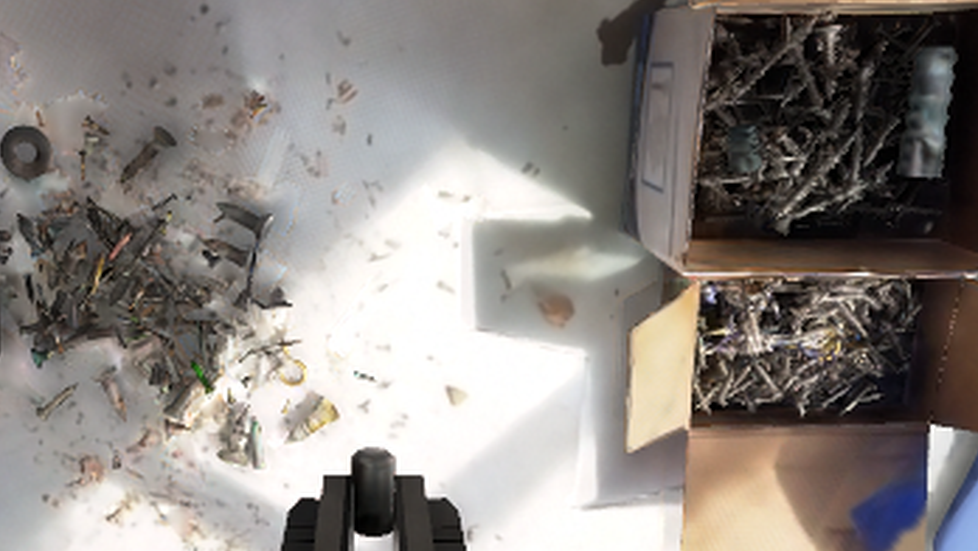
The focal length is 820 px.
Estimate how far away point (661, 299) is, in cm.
31.3
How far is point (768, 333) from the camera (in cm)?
29.5
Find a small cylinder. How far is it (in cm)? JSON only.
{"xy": [369, 476], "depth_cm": 17.6}
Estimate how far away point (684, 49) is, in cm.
25.8
